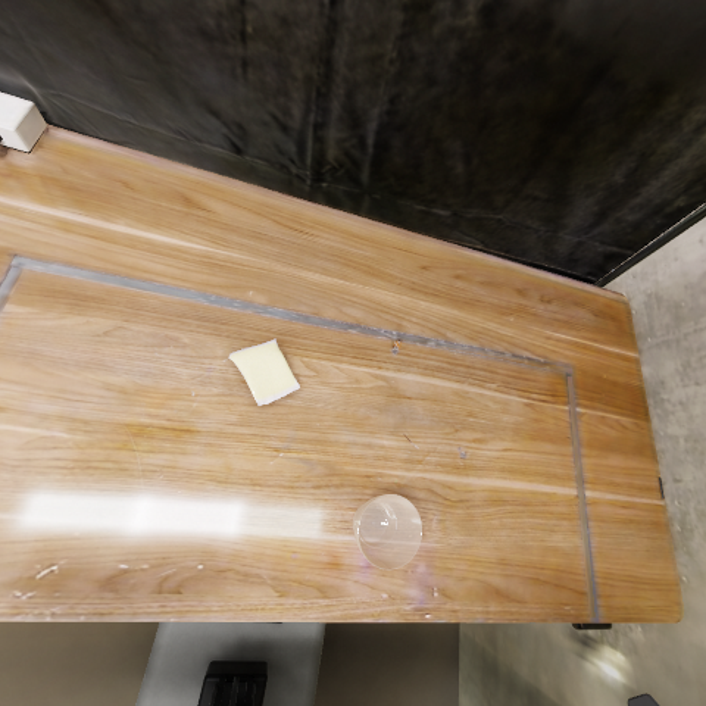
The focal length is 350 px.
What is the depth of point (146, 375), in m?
0.545
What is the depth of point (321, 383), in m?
0.624
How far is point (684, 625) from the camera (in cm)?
69.3
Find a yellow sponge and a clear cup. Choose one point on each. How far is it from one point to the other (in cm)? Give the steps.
Yellow sponge: at (264, 387), depth ≈ 57.3 cm
Clear cup: at (389, 549), depth ≈ 52.2 cm
Gap across the image ≈ 31.0 cm
Depth gap = 57.3 - 52.2 = 5.1 cm
Straight-line distance = sqrt(gap across the image^2 + depth gap^2) = sqrt(31.0^2 + 5.1^2) = 31.4 cm
